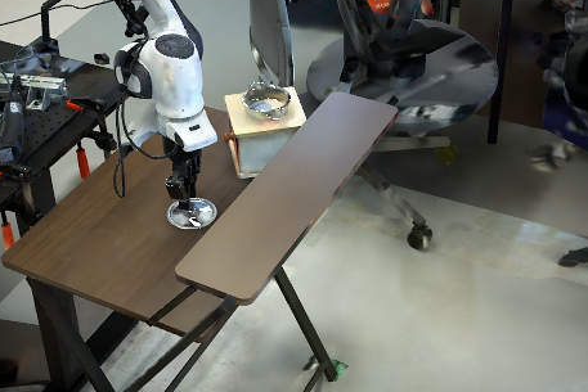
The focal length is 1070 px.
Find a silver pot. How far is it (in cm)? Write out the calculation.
Position in the image: (264, 111)
Edges: (242, 97), (288, 108)
Size in the image = sqrt((288 - 242)^2 + (108 - 97)^2) = 47 px
True size: about 10.0 cm
Depth = focal length * true size / size in the image = 1070 * 10.0 / 47 = 227.7 cm
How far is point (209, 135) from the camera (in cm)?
190.9
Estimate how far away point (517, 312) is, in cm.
282.5
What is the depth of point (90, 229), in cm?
207.5
